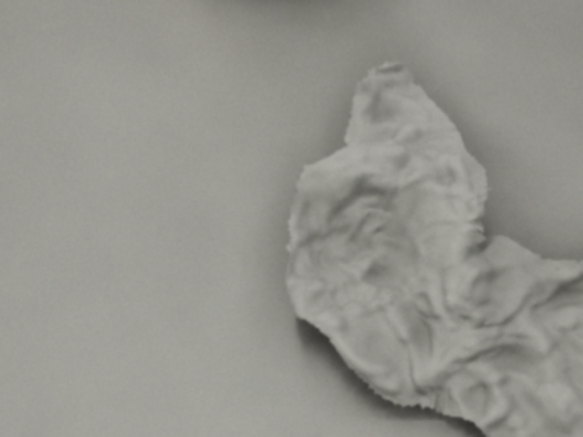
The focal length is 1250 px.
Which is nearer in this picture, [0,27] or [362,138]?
[362,138]

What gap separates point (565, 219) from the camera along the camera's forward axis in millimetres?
321

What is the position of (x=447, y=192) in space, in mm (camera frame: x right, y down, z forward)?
(37, -6, 297)

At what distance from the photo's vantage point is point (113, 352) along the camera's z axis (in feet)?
1.002

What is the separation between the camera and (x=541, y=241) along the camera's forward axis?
318mm

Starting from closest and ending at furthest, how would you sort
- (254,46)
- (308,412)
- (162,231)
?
(308,412) < (162,231) < (254,46)

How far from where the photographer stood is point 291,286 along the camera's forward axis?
293 millimetres

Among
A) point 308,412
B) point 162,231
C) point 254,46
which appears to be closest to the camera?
point 308,412

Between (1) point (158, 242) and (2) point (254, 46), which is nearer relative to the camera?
(1) point (158, 242)

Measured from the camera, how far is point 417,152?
12.09 inches

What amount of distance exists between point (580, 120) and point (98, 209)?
0.425 ft

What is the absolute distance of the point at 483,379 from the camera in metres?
0.290

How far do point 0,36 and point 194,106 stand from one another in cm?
6.0

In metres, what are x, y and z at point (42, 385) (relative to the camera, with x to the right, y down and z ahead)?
(-0.060, 0.040, 0.302)

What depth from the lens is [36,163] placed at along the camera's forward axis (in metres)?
0.328

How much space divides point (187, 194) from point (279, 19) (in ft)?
0.196

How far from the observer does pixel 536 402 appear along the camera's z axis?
0.940ft

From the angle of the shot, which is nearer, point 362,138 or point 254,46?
point 362,138

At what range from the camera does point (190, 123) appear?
1.094 ft

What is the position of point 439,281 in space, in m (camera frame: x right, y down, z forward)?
(0.035, 0.015, 0.294)

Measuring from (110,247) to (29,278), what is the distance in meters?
0.022

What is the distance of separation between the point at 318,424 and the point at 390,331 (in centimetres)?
2.8

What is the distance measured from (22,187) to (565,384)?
146 mm
